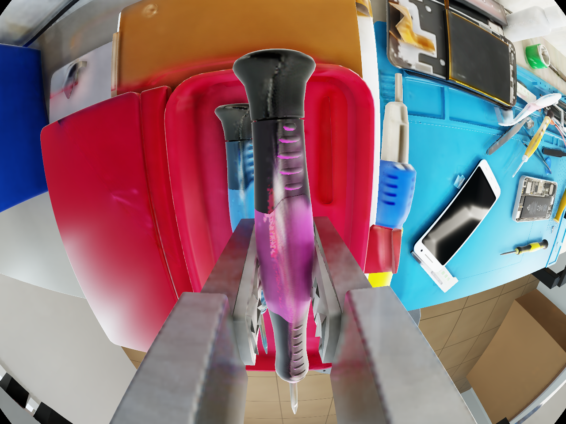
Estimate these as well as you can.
<question>How much distance separates the camera from the magenta screwdriver near column 285, row 237, in metres? Digits only.</question>
<answer>0.047</answer>
<question>I need to know which is nearer the camera, the black rectangular panel near column 484, row 76 or the open silver phone near column 537, row 200.</question>
<answer>black rectangular panel</answer>
<question>Length of the straight line joining the black rectangular panel near column 484, row 76 and the magenta screwdriver near column 285, row 237, in metres? Digits only.</question>
<answer>0.229</answer>
<question>Less than 0.028 meters between the lens and pixel column 256, row 113? Reply YES or NO.</question>
<answer>NO</answer>
<question>Am I right that pixel column 130, row 120 is closer to the camera than the white phone near column 477, row 205, or not? Reply YES or NO.</question>
<answer>YES</answer>
<question>Of the two, pixel column 209, row 240 and pixel column 438, row 397, which one is farther back?</question>
<answer>pixel column 209, row 240</answer>
